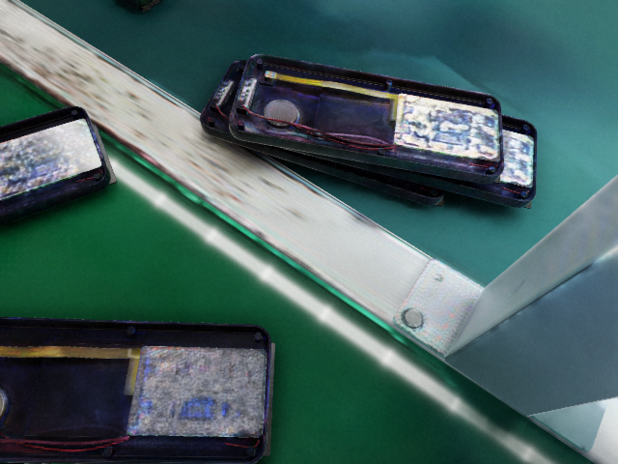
The range from the camera to point [21, 340] is one hundred ninety-six millimetres.
From the viewpoint of this photo, point [74, 56] is two hundred seventy-three millimetres away.
The nearer to the camera, of point [251, 158] and point [318, 344], is point [318, 344].
